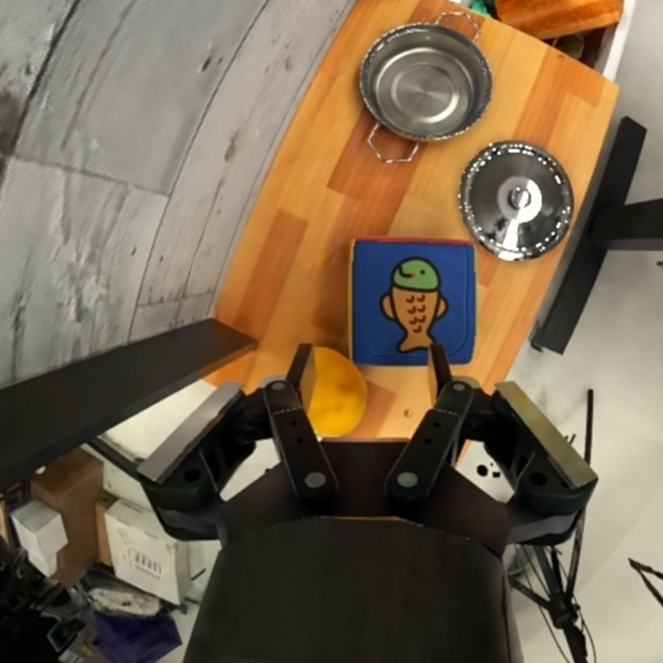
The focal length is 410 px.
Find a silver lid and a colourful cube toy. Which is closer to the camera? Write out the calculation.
Silver lid: pixel (497, 195), depth ≈ 30.3 cm
Colourful cube toy: pixel (407, 275), depth ≈ 23.0 cm
Compare the depths: 23.0 < 30.3
Closer to the camera: colourful cube toy
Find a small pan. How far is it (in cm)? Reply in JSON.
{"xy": [416, 76], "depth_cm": 29.7}
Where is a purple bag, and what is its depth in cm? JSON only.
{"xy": [136, 650], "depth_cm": 85.7}
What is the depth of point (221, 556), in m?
0.07
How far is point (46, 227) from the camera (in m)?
0.12
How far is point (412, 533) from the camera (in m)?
0.07
